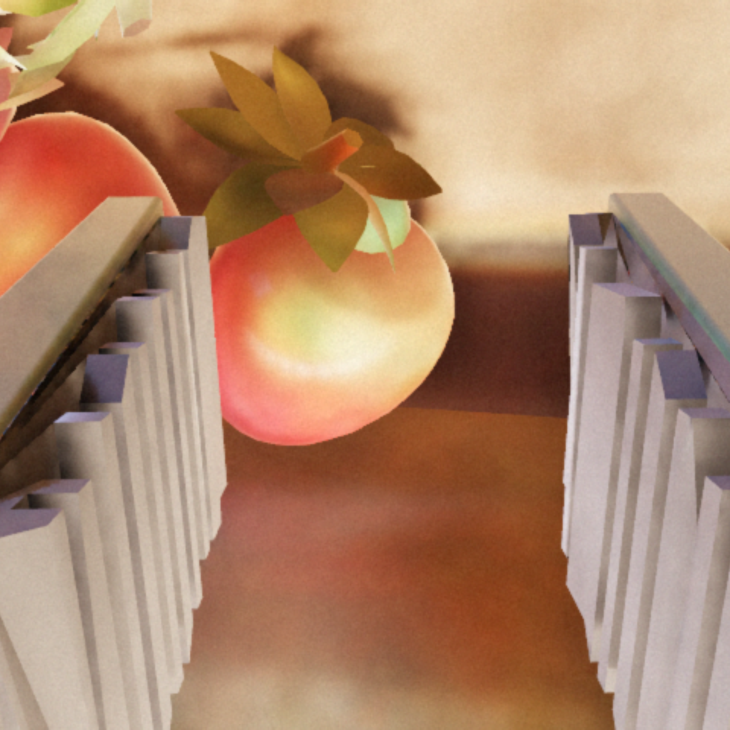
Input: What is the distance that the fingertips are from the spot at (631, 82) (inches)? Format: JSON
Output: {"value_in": 1.3}
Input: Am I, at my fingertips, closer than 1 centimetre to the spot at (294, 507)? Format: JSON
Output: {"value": false}
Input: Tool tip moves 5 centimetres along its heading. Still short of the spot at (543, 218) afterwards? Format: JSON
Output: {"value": false}
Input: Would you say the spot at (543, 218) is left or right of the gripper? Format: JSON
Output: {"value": "right"}
